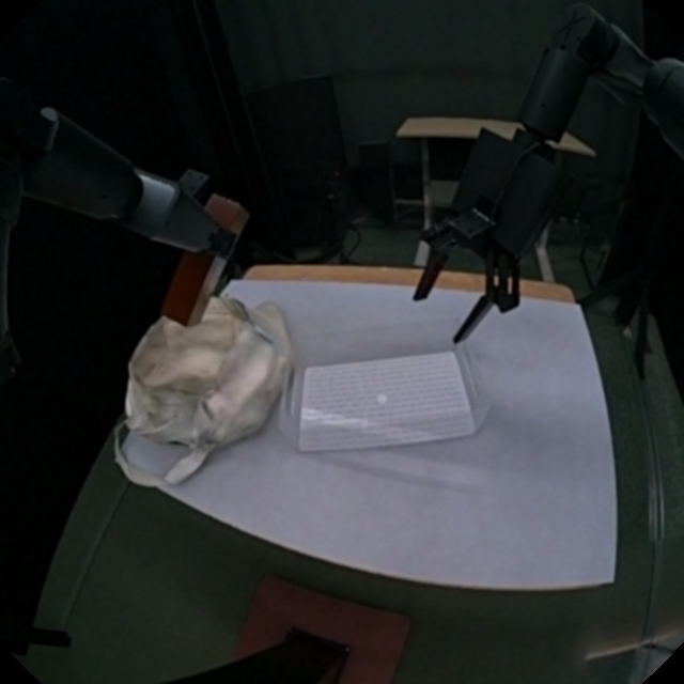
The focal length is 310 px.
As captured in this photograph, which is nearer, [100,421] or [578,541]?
[578,541]

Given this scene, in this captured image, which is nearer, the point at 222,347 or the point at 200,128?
the point at 222,347

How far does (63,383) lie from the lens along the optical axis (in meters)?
1.02

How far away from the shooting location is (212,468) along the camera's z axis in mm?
414

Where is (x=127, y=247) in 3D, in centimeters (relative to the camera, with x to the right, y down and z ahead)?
(-110.0, -48.5, 129.8)

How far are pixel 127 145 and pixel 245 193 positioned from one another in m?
0.83

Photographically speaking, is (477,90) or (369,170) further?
(369,170)

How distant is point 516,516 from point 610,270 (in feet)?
5.50

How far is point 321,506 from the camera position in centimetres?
35.9

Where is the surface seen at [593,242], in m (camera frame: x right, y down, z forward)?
(1.430, -0.568, 1.314)

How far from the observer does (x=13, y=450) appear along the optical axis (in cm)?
73.4

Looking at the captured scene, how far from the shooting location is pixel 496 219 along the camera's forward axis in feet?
0.82

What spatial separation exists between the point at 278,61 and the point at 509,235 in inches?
83.55

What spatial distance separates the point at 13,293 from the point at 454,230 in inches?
59.40

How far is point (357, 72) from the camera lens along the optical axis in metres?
1.40

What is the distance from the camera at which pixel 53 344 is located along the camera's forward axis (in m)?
0.97

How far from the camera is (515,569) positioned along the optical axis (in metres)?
0.26
